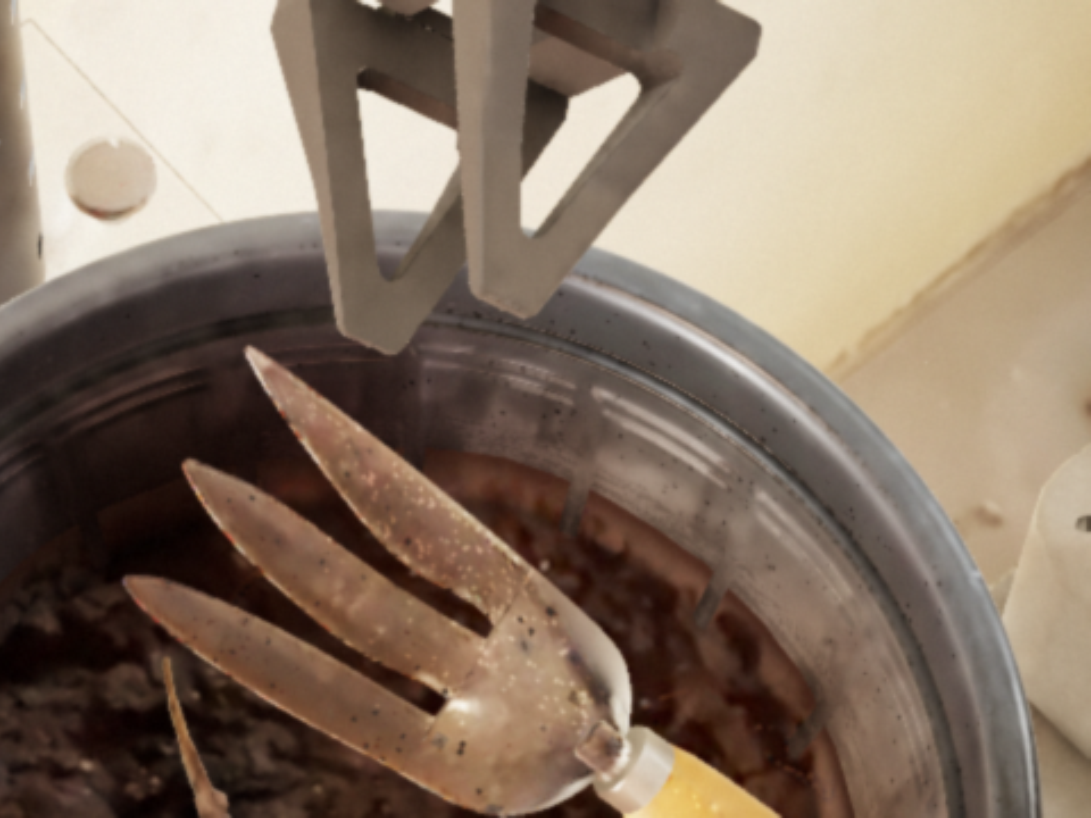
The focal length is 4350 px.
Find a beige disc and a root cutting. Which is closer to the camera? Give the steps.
Beige disc: at (110, 180), depth: about 128.5 cm
Root cutting: at (214, 798), depth: about 112.4 cm
Depths: 112.4 < 128.5
Answer: root cutting
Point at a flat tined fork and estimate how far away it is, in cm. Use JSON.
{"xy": [542, 710], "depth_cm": 90.0}
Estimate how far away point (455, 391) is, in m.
1.15
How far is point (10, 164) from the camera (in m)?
1.19
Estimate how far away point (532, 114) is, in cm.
95.6
